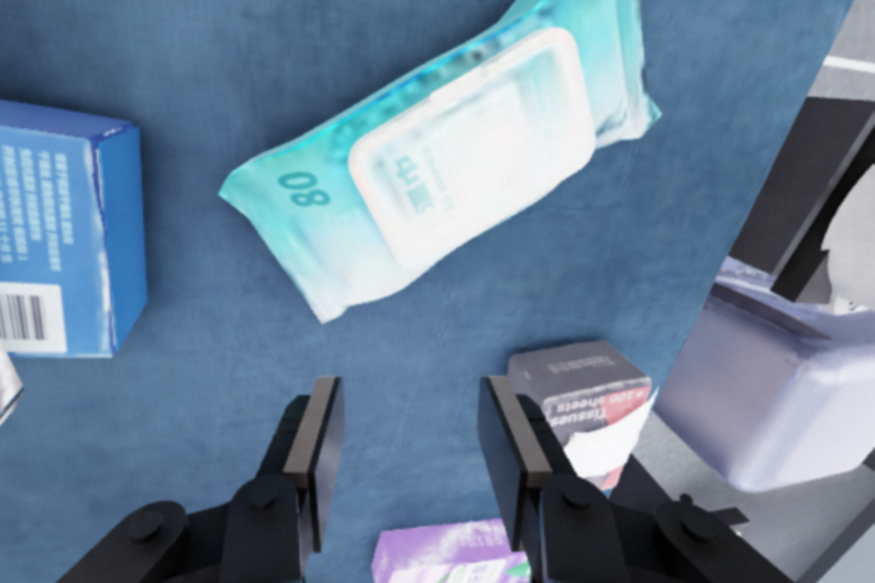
Q1. Tell me the sideways distance I'd have to cover to line up with the teal wet wipes pack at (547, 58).
A: right: 2.2 in B: left: 2.2 in
A1. A

Q2. How far to go forward till I'm level with the purple long box at (444, 570)?
A: 10.9 in B: 3.5 in C: 6.2 in
A2. C

Q3. Up or down, and how much, to bring the fingers in line with the purple long box at (444, 570) in the wrist camera picture?
A: down: 11.3 in B: up: 11.3 in
A3. A

Q4. the blue cookie box at (46, 203) less than 8.1 in from the end effector fingertips
A: No B: Yes
A4. B

Q5. what's the forward distance to the teal wet wipes pack from the fingertips along the tool axis
A: 1.4 in B: 6.3 in C: 2.9 in
A5. C

